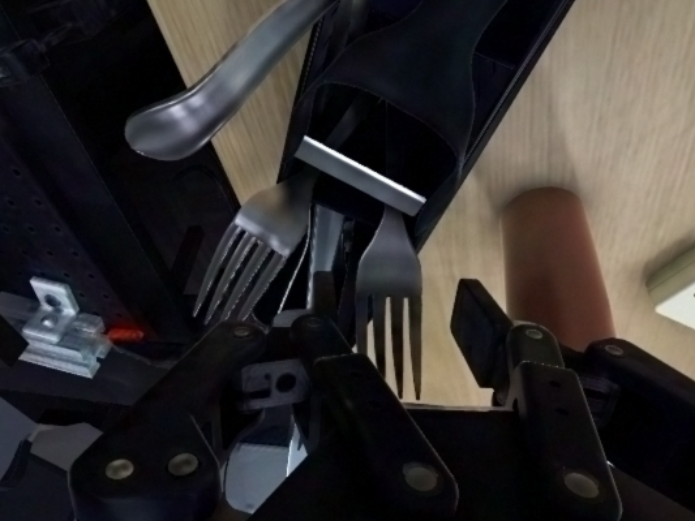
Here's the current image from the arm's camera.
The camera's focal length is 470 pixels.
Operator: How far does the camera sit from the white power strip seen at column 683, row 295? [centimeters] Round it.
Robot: 30 cm
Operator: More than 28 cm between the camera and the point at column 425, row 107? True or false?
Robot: false
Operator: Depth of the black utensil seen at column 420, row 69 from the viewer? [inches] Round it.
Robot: 5 in
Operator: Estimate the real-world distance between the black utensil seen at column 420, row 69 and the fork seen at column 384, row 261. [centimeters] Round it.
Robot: 7 cm
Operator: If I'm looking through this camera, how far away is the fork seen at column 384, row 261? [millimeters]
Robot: 183 mm
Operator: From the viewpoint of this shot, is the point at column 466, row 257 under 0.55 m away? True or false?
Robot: true
